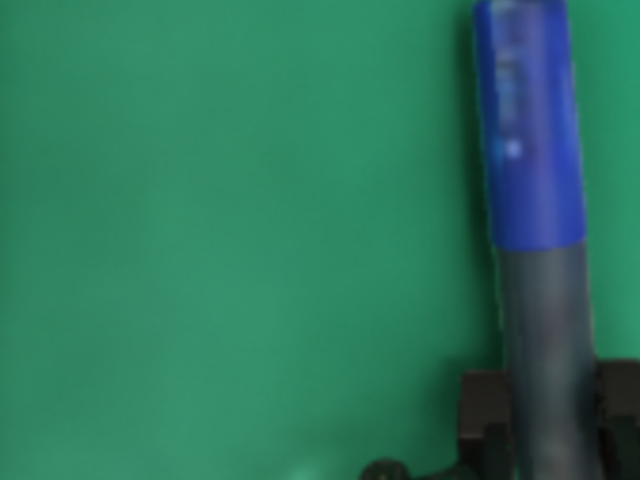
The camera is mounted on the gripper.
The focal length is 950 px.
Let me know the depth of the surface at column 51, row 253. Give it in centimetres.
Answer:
15.7 cm.
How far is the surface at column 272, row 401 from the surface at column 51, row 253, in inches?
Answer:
1.7 in.
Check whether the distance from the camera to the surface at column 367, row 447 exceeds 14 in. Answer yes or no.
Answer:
No.
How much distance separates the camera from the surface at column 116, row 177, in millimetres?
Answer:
157 mm.
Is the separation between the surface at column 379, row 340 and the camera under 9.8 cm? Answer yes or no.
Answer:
No.
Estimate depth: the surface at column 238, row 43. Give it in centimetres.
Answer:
15.7 cm.
